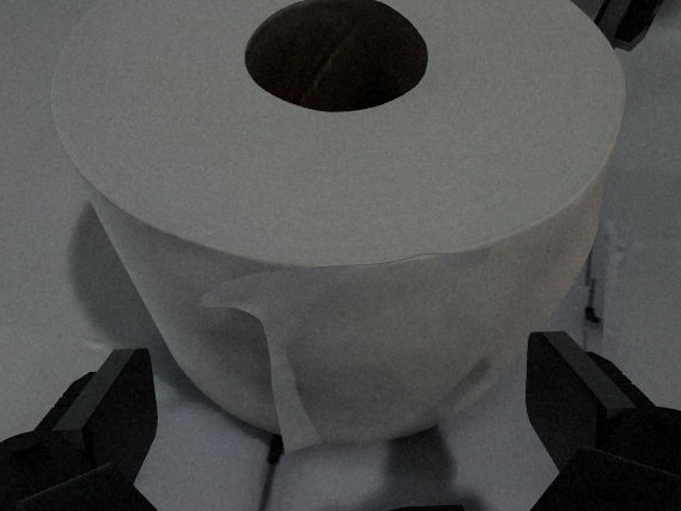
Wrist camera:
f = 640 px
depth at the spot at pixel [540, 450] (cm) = 21
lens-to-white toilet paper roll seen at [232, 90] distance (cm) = 15
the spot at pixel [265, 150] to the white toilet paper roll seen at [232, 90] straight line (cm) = 2
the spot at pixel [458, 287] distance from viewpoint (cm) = 13
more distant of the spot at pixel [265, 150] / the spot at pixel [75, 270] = spot at pixel [75, 270]
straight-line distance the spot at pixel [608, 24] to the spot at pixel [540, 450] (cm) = 13
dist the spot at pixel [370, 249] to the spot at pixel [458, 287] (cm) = 2
